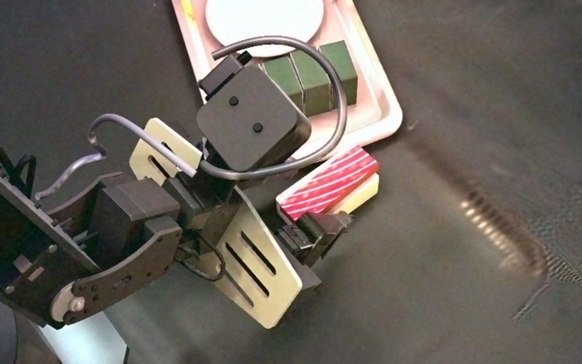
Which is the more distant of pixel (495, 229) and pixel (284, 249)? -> pixel (495, 229)
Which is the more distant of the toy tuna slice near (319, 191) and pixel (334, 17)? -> pixel (334, 17)
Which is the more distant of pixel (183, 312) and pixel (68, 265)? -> pixel (183, 312)
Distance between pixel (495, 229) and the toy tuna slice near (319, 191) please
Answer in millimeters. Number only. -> 134
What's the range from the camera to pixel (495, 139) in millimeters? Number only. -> 660
